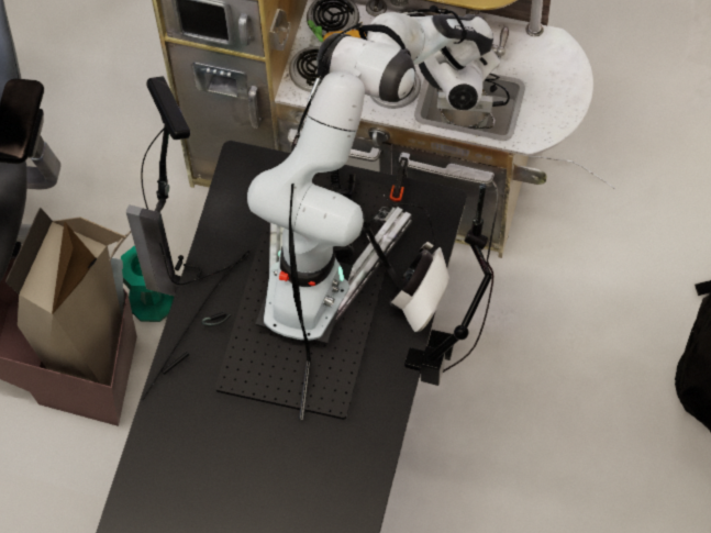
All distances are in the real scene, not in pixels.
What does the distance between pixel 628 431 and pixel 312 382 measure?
108.4 cm

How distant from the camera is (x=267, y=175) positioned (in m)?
4.032

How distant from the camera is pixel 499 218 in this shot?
5.039m

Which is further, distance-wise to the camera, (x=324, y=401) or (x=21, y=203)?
(x=21, y=203)

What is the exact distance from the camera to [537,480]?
491.8 centimetres

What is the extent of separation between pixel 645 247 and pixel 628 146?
1.060 feet

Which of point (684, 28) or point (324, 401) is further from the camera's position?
point (684, 28)

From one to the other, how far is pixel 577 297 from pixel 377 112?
81.6cm

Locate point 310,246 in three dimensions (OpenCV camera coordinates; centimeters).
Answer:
(-9.6, -4.2, 407.6)

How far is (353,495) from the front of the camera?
4164 mm

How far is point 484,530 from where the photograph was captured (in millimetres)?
4861

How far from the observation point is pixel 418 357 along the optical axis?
168.84 inches

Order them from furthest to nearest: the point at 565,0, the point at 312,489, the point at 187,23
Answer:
the point at 565,0
the point at 187,23
the point at 312,489

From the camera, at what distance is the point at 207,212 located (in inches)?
176.88

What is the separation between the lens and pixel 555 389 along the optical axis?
5.034 meters

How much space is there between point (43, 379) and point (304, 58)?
105.5cm

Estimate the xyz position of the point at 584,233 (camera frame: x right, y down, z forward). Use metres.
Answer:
(0.630, -0.091, 5.244)
